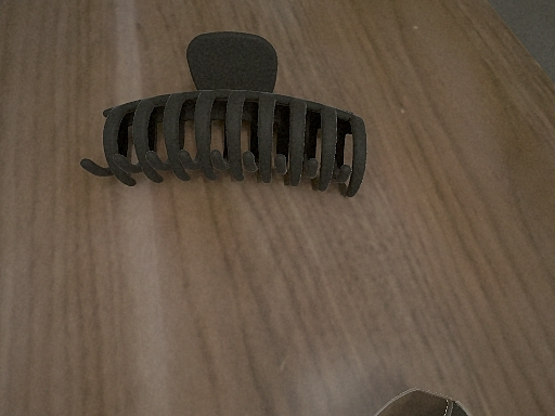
Query: In this picture, how far from the camera is the point at x=553, y=219 (metres)?
Result: 0.145 metres
Query: how far apart the point at x=0, y=125 and the point at x=302, y=114
[metres]
Result: 0.155 metres
Query: Out of the point at x=0, y=125 and the point at x=195, y=33, which is closer in?
Result: the point at x=0, y=125
Query: What's the z-distance of the point at x=199, y=185 from the camera (metres)?
Result: 0.155 metres
